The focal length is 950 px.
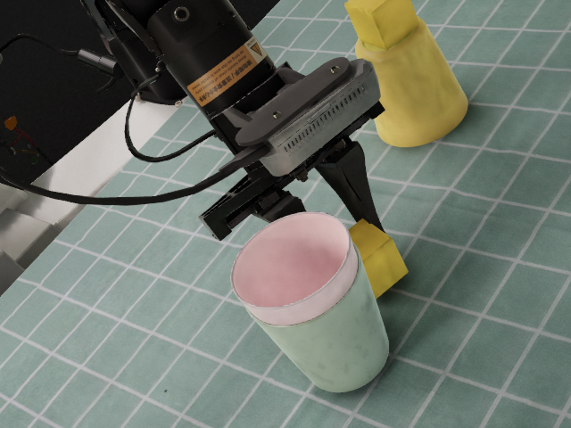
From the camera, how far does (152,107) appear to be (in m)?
1.011

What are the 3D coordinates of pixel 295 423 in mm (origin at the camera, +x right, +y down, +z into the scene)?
(6, 132, 597)

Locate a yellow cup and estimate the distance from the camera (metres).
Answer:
(422, 114), 0.729 metres

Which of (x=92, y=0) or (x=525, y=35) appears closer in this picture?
(x=525, y=35)

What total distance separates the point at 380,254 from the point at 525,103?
0.198 m

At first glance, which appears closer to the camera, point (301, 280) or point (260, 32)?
point (301, 280)

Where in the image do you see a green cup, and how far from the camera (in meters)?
[339, 345], 0.559 meters

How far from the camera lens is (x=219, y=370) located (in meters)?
0.659

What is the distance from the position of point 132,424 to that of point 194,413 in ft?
0.161

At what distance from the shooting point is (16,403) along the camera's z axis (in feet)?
2.373

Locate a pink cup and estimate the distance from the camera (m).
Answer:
[278, 274], 0.601 m

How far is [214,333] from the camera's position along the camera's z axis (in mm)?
689

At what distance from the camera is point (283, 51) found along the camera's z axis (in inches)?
36.89

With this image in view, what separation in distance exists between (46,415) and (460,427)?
317 mm

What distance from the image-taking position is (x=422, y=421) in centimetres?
56.2

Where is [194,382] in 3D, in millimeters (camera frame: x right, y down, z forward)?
(-64, 118, 662)

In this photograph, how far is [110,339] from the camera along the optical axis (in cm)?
73.1

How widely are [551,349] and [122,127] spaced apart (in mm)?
614

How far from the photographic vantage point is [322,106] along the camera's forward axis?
0.544m

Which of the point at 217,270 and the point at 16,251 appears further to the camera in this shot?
the point at 16,251
